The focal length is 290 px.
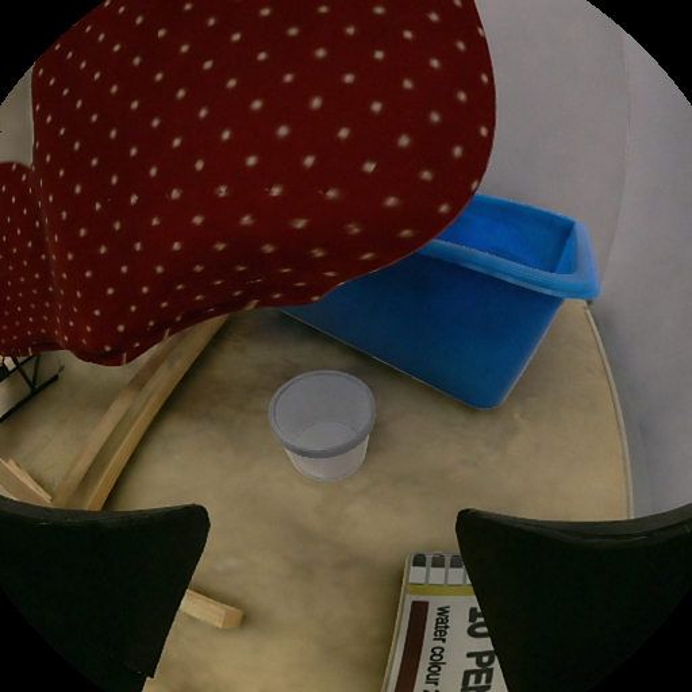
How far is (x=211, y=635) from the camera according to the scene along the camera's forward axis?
0.289 feet

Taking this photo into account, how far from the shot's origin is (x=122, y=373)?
0.264m

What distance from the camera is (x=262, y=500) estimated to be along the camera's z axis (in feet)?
0.534

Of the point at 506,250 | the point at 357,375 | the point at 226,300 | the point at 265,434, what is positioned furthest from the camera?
the point at 506,250

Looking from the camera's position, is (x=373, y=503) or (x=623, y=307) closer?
(x=373, y=503)

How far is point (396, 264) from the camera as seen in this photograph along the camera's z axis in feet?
0.597

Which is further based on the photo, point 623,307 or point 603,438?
point 623,307

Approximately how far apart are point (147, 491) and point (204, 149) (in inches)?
8.50

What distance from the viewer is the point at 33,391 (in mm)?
223

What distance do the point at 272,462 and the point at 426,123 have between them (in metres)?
0.204

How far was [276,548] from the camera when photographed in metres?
0.138

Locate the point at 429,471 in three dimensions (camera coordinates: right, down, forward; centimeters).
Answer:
(5.5, 8.3, 17.6)

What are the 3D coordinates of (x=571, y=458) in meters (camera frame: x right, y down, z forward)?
(0.173, 0.087, 0.164)

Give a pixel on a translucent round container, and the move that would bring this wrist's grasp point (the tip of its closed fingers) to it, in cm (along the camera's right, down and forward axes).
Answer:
[306,468], offset (-1.9, 2.0, 7.9)

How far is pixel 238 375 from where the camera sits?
260 mm

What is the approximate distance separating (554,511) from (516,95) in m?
0.532

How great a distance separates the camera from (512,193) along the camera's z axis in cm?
37.6

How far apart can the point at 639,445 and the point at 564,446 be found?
0.123m
